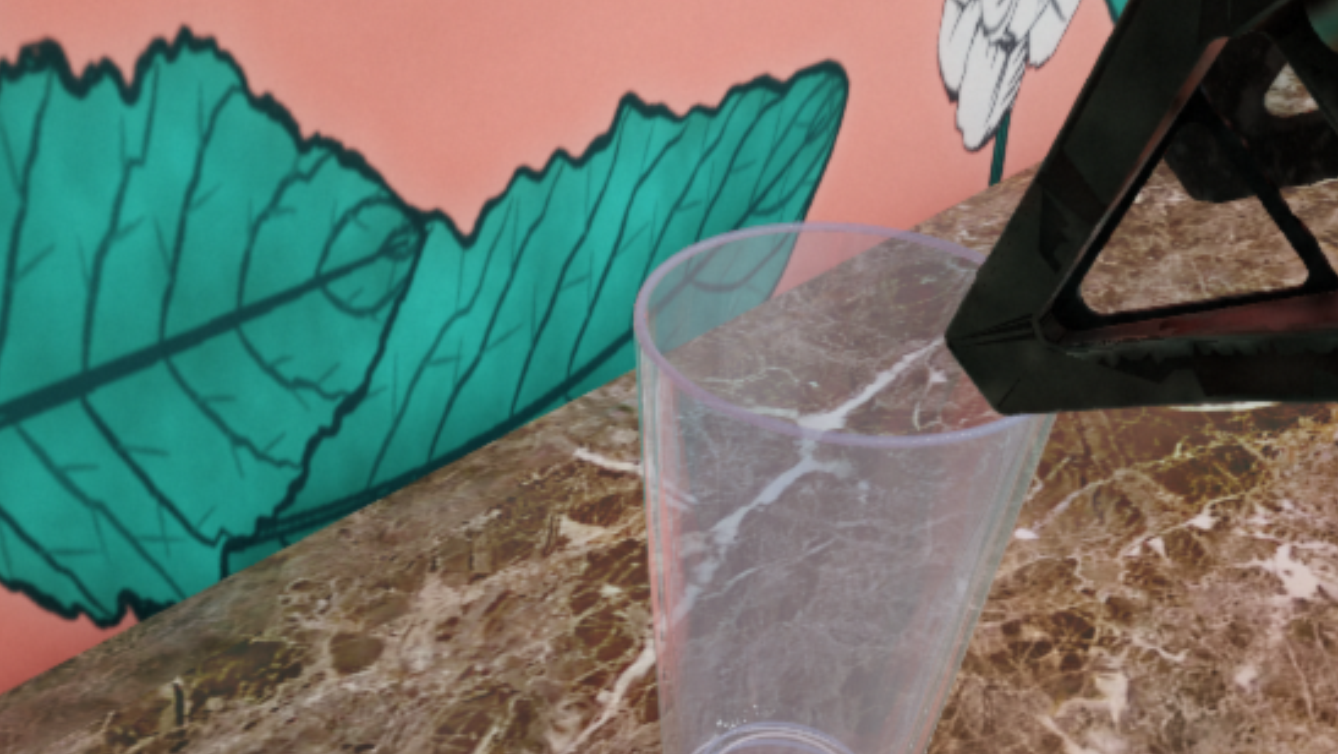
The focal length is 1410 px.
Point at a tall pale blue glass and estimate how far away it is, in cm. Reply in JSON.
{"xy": [827, 600], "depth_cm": 26.0}
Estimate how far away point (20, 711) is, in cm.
37.7
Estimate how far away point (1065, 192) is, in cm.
17.0
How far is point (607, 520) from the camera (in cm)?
44.9
